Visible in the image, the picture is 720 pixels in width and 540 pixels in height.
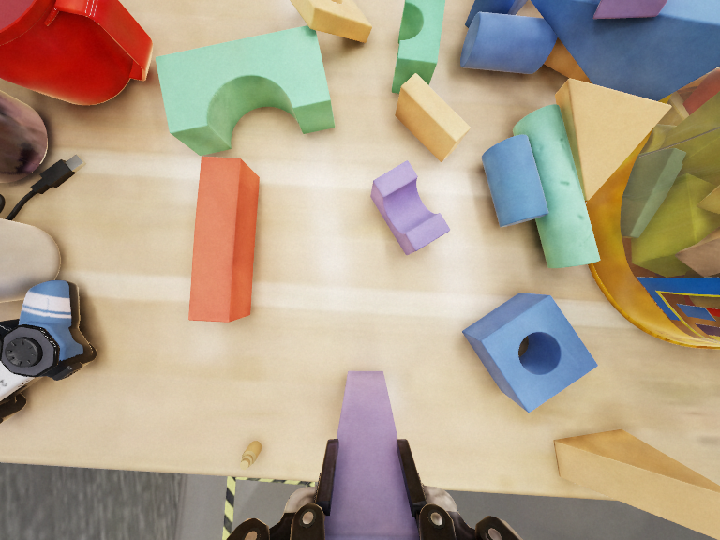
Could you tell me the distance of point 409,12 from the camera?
0.212m

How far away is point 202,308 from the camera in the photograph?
7.60 inches

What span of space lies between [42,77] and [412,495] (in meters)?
0.411

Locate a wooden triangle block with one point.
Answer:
[603,141]

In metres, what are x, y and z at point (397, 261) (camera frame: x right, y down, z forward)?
(0.041, -0.010, 0.234)

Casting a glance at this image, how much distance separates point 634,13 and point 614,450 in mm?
361

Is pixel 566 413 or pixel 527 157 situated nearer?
pixel 527 157

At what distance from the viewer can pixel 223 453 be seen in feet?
0.742

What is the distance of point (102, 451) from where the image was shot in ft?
0.742

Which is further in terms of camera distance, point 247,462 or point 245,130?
point 245,130

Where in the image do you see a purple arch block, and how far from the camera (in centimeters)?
(406, 203), 21.5 centimeters

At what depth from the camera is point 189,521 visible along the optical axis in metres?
1.219

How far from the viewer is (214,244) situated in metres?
0.195

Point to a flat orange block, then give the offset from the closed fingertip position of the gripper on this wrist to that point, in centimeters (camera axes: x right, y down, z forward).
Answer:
(438, 121), offset (6.8, -24.2, 7.5)

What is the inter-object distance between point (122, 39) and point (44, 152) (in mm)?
153

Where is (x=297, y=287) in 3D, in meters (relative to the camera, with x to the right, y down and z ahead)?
(-0.066, 0.018, 0.233)

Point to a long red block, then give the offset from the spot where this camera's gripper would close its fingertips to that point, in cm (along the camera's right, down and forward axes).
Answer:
(224, 224), offset (-12.6, -14.7, 7.1)

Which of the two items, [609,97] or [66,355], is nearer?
[609,97]

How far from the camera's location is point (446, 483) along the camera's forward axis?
0.741 ft

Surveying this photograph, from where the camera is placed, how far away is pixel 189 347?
0.755 feet

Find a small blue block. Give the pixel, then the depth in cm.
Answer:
[502, 45], 20.9 cm

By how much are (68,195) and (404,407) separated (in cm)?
42.5

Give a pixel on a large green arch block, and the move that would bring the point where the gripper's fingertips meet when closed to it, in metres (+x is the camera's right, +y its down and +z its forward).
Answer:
(194, 76), offset (-0.157, -0.284, 0.076)
